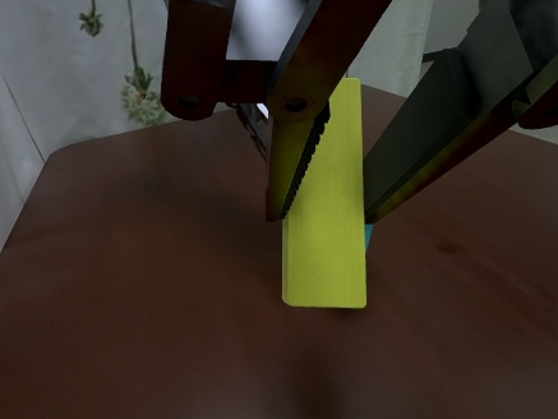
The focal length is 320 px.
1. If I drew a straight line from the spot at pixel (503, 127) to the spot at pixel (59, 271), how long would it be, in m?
0.313
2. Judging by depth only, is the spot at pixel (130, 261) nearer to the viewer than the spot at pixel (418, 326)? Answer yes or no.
no
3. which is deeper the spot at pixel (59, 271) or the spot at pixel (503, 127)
spot at pixel (59, 271)
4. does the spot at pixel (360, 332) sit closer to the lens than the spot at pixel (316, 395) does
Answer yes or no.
no
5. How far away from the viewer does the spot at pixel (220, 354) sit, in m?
0.193
